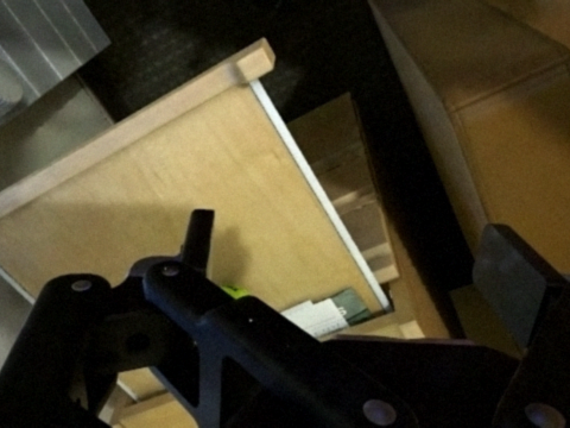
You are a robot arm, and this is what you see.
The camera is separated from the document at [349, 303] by 52.3 cm.
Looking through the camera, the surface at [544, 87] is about 39.7 cm away.
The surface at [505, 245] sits 14.7 cm from the camera.
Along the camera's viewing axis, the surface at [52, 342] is 8.7 cm out.
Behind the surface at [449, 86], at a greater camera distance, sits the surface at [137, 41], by 63.4 cm.
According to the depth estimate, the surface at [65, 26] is 78.4 cm from the camera.
